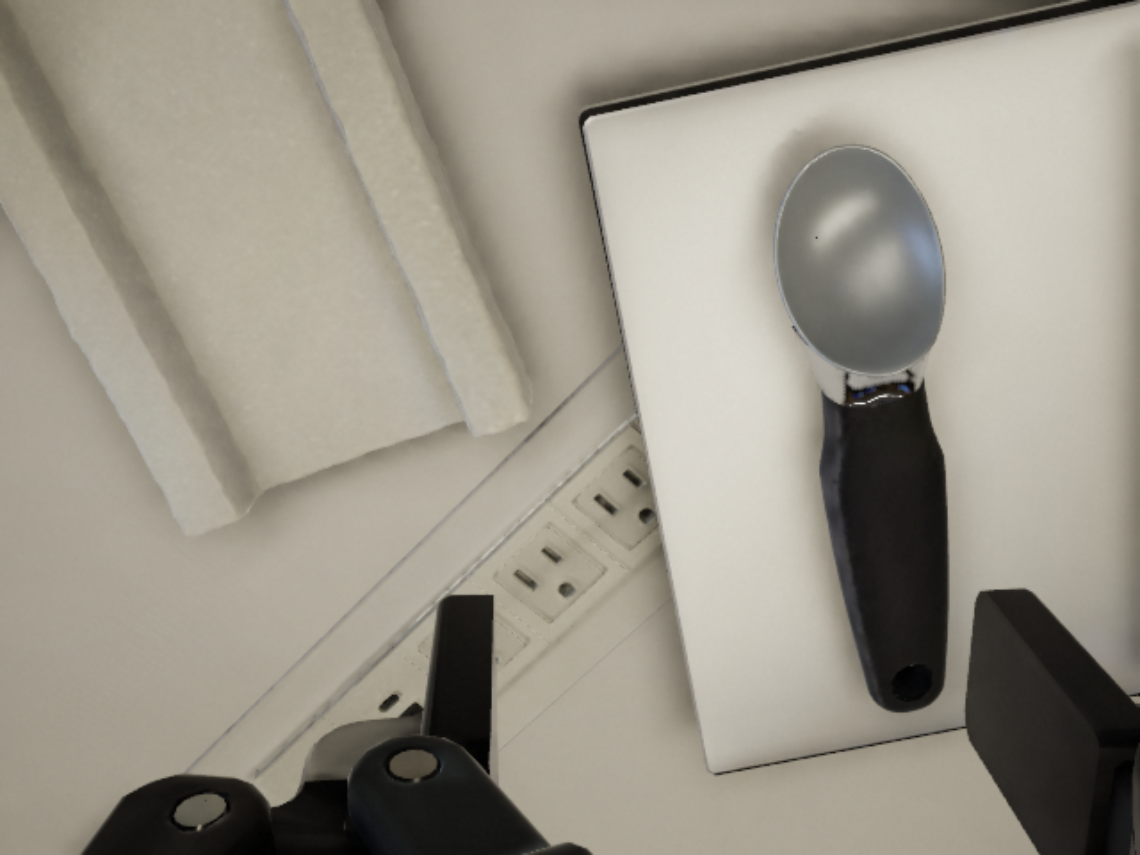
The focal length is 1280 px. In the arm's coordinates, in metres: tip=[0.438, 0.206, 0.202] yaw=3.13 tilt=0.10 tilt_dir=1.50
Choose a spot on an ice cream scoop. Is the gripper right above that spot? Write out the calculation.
Ice cream scoop: pixel (852, 196)
Spot straight below the gripper: (619, 226)
Gap right in the picture ≈ 0.064 m
Gap up in the picture ≈ 0.010 m
Picture right, in the arm's axes = (cos(yaw), sin(yaw)) = (cos(3.13), sin(3.13)) = (-1.000, 0.012)
Picture up, in the arm's axes = (-sin(yaw), cos(yaw)) = (-0.012, -1.000)
Move = gap right × picture right + gap up × picture up = 0.064 × (-1.000, 0.012) + 0.010 × (-0.012, -1.000) = (-0.064, -0.009) m
Goal = tip + move = (0.438, 0.206) + (-0.064, -0.009) = (0.374, 0.197) m
Distance to move = √((-0.064)² + (-0.009)²) = 0.065 m
Lined up (within 0.02 m)? 0.065 ≥ 0.02, so no
